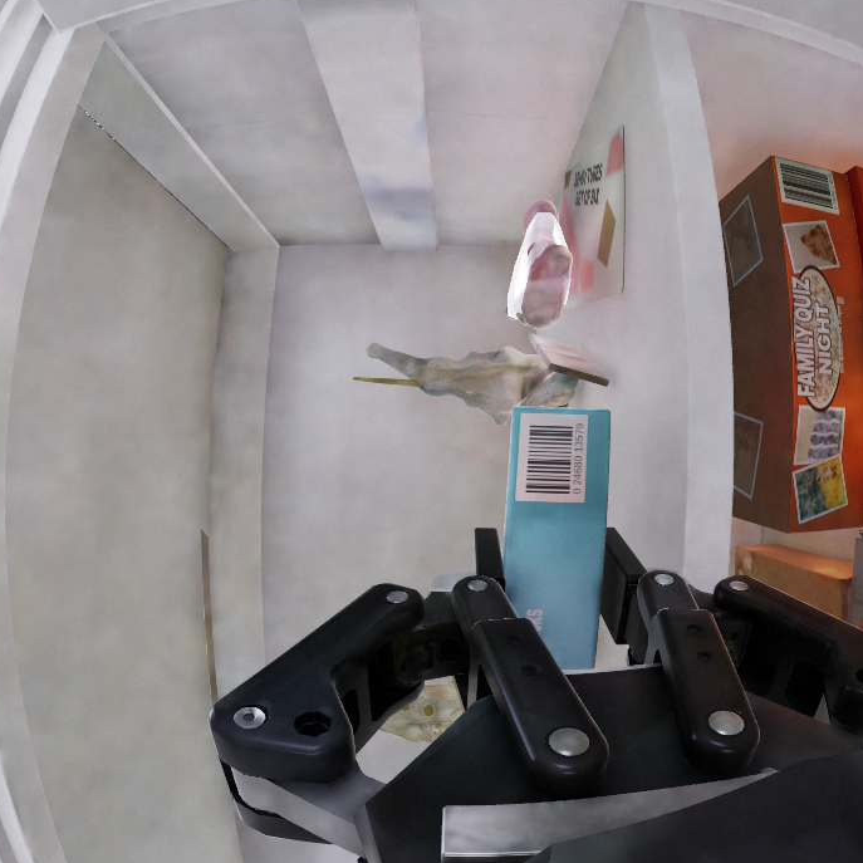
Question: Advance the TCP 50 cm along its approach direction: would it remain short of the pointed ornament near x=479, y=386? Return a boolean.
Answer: False

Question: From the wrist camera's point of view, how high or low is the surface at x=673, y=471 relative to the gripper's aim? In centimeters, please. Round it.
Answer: Up 2 cm.

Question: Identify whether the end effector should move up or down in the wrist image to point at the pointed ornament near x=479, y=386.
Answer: Up.

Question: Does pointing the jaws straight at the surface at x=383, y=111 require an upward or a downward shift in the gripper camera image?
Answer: Up.

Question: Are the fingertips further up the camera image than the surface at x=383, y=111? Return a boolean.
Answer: False.

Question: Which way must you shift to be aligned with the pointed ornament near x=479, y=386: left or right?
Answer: Left.

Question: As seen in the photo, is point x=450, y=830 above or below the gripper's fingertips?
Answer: Below.

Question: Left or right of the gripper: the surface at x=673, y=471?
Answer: Right.

